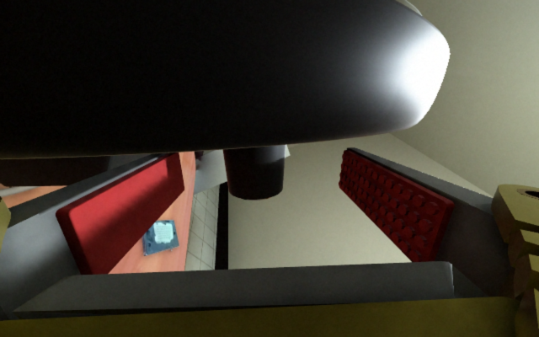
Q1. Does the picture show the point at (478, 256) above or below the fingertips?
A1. below

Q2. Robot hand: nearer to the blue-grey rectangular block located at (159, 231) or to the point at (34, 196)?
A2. point at (34, 196)

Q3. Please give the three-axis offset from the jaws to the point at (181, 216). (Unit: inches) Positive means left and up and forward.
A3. 7.5, -8.3, 10.8

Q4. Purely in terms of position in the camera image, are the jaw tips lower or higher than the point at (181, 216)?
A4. higher

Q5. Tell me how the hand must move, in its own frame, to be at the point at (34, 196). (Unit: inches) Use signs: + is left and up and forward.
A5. 9.7, -2.4, 3.3

